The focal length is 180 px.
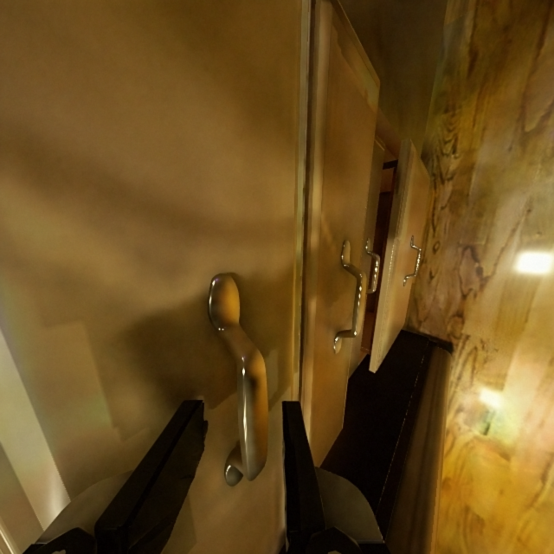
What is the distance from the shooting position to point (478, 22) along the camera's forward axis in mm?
465

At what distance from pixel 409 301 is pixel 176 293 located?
0.813m

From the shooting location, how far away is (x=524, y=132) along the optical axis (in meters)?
0.447

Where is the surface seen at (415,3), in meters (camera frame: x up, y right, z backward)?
(0.439, 0.222, -0.290)

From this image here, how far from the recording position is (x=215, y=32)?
63mm

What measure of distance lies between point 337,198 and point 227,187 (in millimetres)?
111

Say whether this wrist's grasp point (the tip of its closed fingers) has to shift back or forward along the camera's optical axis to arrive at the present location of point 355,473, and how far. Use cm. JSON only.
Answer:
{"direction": "forward", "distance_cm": 20.8}

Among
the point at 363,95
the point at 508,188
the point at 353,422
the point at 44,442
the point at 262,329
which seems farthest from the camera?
the point at 508,188

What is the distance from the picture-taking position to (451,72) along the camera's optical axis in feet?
1.675

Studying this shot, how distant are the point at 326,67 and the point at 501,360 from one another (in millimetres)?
856

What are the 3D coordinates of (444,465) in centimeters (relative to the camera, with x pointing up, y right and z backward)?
(-71.8, 63.9, -68.8)

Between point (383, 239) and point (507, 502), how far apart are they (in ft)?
3.086

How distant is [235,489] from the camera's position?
0.111 metres

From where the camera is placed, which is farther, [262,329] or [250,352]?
[262,329]

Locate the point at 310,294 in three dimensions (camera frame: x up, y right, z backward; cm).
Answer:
(-1.5, 2.9, -15.4)

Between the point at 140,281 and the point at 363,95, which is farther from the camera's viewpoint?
the point at 363,95

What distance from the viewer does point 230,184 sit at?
0.076 m

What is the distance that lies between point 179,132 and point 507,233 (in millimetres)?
791

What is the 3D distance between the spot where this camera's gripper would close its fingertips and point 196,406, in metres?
0.021

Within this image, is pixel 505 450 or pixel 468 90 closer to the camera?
pixel 468 90

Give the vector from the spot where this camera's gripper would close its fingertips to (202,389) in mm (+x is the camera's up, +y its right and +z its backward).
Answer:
(9, -20, -8)

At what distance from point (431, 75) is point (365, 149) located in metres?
0.537

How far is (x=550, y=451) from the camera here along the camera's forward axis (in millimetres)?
505

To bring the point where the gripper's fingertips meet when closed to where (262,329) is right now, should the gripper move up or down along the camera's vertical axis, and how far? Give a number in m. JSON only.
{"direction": "up", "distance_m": 0.030}

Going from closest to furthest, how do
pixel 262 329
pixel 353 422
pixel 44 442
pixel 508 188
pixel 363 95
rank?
1. pixel 44 442
2. pixel 262 329
3. pixel 363 95
4. pixel 353 422
5. pixel 508 188

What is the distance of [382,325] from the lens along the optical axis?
387mm

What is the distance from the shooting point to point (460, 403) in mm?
622
